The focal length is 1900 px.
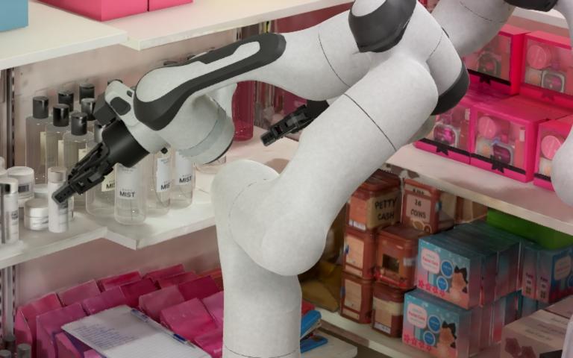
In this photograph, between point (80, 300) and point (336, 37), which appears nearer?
point (336, 37)

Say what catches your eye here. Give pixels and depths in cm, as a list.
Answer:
- reddish-brown tin [405, 250]: 365.6 cm
- blue carton [440, 275]: 363.0 cm

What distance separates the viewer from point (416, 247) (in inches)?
144.47

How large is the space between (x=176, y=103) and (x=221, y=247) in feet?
0.910

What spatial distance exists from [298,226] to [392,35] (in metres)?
0.315

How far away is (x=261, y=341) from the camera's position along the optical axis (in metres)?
2.658

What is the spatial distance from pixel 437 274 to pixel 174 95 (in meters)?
0.965

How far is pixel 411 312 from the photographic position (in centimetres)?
365.6

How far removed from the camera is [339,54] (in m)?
2.794

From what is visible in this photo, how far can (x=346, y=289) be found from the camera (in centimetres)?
377.6

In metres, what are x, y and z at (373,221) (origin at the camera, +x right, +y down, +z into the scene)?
(0.169, 0.083, 3.690)

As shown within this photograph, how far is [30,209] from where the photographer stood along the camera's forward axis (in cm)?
313.1

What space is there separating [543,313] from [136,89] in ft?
3.453

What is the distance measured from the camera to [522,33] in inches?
140.40

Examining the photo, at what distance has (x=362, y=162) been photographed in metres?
2.614

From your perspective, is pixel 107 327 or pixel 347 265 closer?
pixel 107 327

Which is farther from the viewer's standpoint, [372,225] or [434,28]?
[372,225]

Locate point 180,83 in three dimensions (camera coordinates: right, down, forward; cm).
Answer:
(-15.9, -14.2, 284.7)
